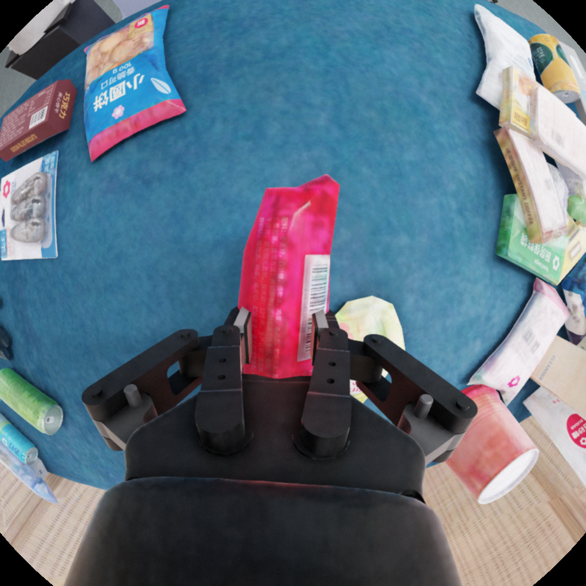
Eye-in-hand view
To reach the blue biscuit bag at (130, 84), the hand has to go left.
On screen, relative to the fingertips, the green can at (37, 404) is lower.
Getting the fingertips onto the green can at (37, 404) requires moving 36.2 cm to the left, 16.1 cm down and 1.4 cm forward.
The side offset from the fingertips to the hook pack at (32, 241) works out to 29.9 cm to the left.
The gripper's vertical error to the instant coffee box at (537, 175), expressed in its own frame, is 12.3 cm up.
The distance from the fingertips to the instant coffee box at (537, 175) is 29.1 cm.
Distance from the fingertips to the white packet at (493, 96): 31.2 cm.
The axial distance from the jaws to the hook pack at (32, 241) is 6.5 cm.
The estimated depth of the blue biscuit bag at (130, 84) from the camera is 16.1 cm.
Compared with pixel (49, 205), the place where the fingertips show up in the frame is lower.
